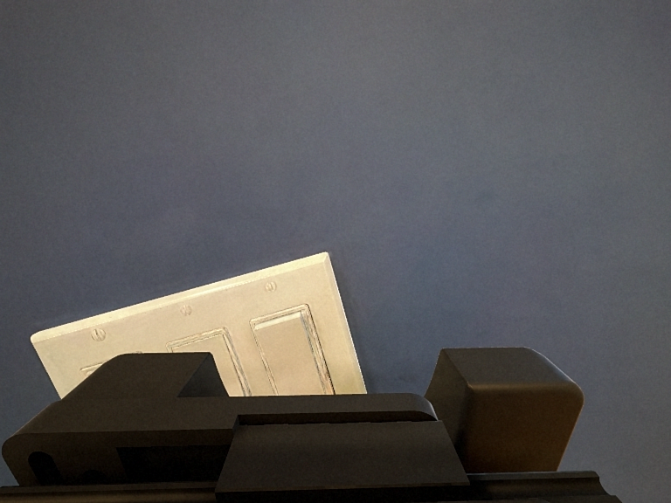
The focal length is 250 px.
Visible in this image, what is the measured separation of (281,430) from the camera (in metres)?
0.034

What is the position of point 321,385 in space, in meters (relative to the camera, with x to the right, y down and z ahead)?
(-0.008, 0.078, 0.145)

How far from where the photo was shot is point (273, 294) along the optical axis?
13.6 cm

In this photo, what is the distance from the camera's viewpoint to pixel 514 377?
0.042m

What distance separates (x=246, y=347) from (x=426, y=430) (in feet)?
0.411

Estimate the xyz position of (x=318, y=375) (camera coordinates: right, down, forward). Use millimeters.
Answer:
(-10, 72, 144)

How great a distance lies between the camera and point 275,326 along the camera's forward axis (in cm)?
13.3

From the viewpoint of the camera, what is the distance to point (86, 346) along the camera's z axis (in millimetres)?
132

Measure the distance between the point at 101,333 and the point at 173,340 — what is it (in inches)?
1.39

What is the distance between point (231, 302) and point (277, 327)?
2.8 centimetres

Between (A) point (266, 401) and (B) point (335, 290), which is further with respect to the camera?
(B) point (335, 290)

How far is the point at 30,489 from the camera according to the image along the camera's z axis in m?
0.033

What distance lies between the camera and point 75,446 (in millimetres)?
34

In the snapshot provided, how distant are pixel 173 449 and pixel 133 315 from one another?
0.411ft

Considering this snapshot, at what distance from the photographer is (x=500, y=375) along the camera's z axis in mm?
43
